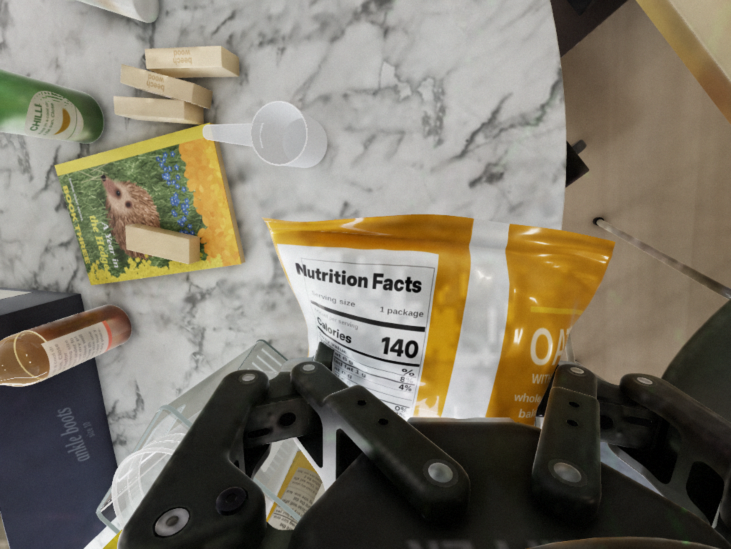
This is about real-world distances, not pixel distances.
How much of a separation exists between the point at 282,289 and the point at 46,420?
297 mm

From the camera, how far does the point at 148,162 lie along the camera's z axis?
13.08 inches

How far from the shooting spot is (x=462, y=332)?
4.50 inches

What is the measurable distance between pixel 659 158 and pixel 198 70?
3.428 ft

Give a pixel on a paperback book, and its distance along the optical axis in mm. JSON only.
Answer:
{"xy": [161, 196], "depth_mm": 337}

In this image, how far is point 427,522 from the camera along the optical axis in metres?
0.064

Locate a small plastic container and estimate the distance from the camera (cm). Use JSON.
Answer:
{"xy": [280, 138], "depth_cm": 30.1}

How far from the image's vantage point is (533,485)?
70 mm

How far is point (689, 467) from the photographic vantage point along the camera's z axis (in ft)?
0.298

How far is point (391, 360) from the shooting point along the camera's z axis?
119 mm

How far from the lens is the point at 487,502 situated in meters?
0.069

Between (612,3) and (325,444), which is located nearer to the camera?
(325,444)

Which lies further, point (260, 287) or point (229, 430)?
point (260, 287)

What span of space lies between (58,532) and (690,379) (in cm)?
85.7

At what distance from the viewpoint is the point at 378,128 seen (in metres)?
0.284

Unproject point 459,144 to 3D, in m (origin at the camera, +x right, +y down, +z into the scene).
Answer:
(0.075, -0.103, 0.272)

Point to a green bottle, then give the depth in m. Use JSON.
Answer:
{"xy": [51, 119], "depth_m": 0.298}

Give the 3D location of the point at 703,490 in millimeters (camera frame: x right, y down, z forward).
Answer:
(90, 58, 92)

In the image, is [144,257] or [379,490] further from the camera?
[144,257]

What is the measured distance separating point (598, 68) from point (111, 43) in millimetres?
1006

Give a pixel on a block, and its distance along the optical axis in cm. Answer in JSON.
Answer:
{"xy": [204, 98], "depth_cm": 30.2}
